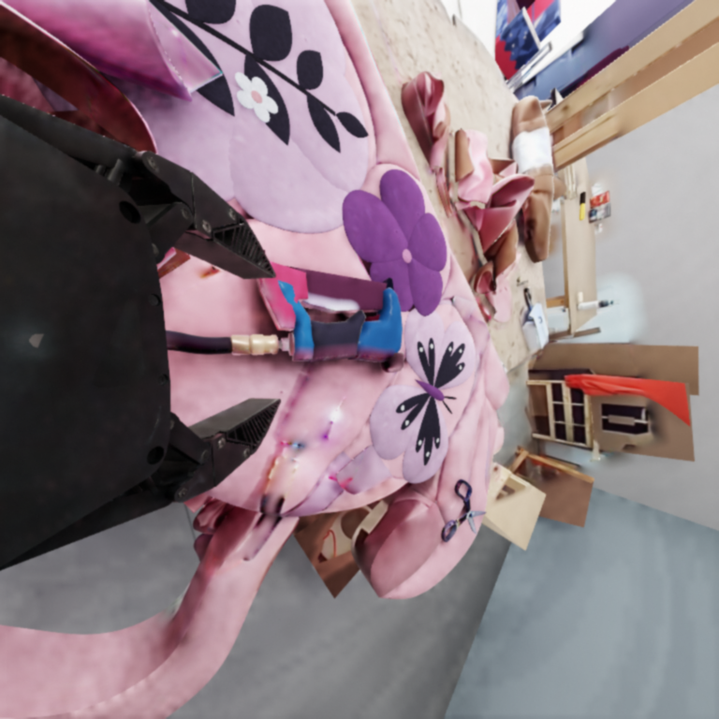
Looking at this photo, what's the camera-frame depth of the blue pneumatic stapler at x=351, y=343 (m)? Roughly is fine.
0.27 meters.

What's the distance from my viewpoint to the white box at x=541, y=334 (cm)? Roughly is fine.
97 centimeters.

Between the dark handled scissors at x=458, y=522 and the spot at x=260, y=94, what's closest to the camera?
The spot at x=260, y=94.

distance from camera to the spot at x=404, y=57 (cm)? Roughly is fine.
51 centimeters.

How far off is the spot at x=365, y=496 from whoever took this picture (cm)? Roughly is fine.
36 centimeters.

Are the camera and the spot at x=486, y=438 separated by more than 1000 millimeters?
Nope.

